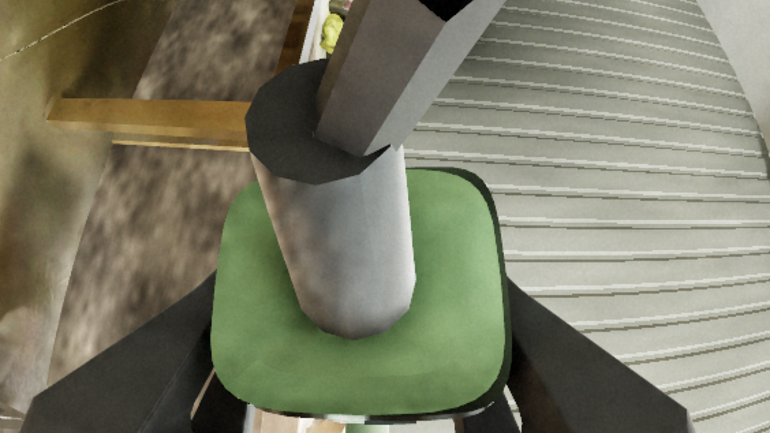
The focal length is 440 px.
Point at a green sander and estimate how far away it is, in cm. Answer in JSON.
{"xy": [366, 317], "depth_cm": 5.0}
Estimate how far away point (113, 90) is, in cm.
141.7
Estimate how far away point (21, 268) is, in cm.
96.0
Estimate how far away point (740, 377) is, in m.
1.05
